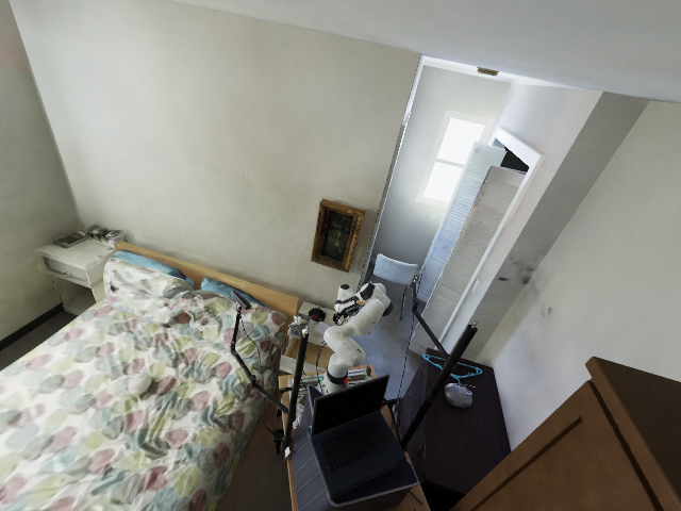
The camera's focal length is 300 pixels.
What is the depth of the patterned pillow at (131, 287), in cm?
245.5
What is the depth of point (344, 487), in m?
1.149
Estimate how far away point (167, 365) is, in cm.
209.0
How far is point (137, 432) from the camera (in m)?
1.735
